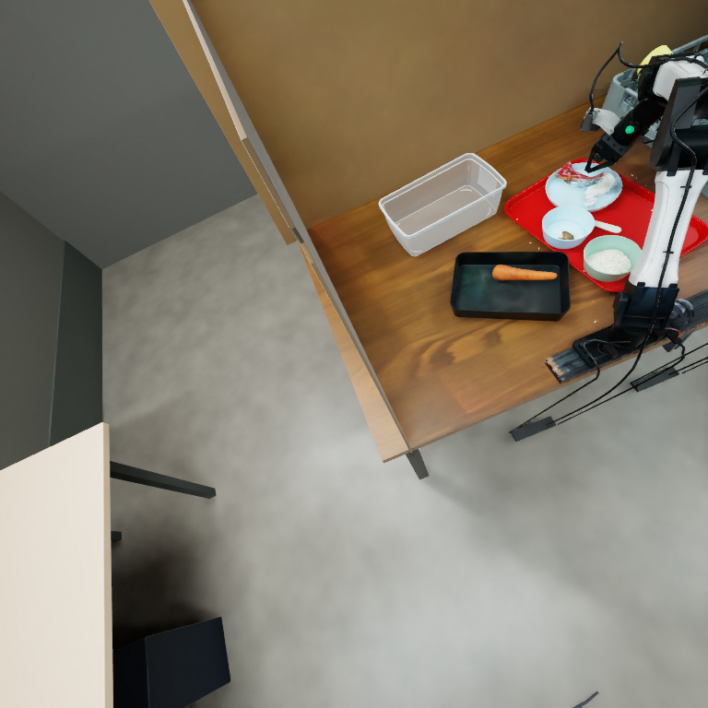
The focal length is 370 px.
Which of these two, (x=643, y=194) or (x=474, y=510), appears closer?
(x=643, y=194)

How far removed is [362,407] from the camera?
3.004 ft

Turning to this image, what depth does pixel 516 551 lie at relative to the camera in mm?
1342

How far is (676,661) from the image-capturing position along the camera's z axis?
1121 mm

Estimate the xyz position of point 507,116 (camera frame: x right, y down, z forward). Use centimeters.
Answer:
(47.6, -73.7, 116.0)

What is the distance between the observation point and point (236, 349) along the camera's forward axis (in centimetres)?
208.0

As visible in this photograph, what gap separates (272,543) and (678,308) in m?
1.563

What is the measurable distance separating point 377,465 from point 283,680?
0.820 m

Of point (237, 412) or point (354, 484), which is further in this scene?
point (237, 412)

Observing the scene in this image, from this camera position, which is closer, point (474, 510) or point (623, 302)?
point (623, 302)

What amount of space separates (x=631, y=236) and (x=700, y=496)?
989mm

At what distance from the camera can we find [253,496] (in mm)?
1672

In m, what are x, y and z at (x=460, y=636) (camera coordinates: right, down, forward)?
(0.362, 0.961, 1.271)

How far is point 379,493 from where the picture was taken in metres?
1.547

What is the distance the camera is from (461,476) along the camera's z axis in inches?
59.10

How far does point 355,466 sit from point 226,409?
0.751 metres

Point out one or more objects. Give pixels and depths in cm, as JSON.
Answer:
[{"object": "orange carrot", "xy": [510, 272], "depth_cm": 94.6}, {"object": "black bin", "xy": [471, 277], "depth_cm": 100.7}, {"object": "white crumpled tissue", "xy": [602, 187], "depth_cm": 101.3}, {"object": "red crumpled wrapper", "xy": [572, 177], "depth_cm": 104.4}, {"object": "light blue bowl", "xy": [580, 230], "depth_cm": 98.6}, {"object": "green bowl", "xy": [628, 248], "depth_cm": 90.0}]

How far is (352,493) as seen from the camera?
5.161 ft
